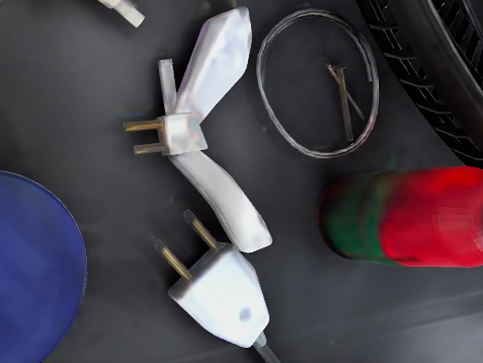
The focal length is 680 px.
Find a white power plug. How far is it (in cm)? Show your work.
Position in the image: (227, 304)
Edges: (189, 314), (244, 256)
Size in the image = √((244 - 189)² + (314 - 256)²) = 80 px
Physical size ≈ 3.4 cm
Depth = focal length · physical size / size in the image = 680 · 3.4 / 80 = 28.9 cm
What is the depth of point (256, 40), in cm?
32.1
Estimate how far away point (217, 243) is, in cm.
29.4
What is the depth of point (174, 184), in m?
0.298
